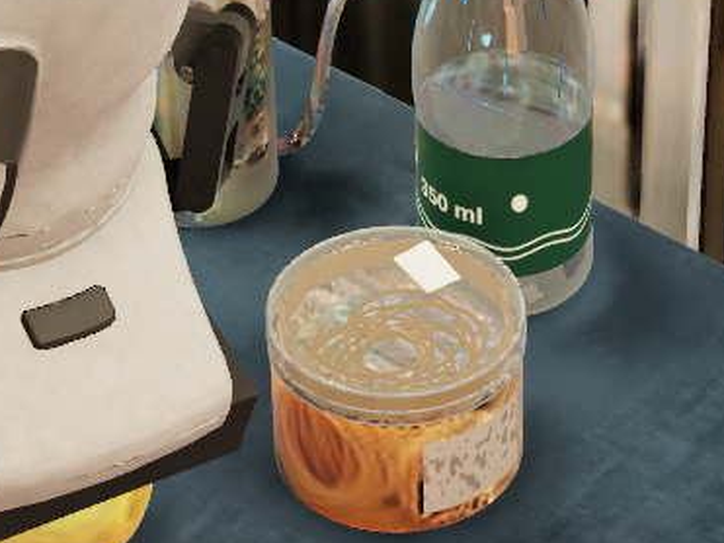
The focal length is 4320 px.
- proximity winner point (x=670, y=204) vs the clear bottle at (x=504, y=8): The clear bottle at (x=504, y=8)
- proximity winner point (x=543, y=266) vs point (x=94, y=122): Point (x=94, y=122)
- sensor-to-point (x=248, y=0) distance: 4.9 ft
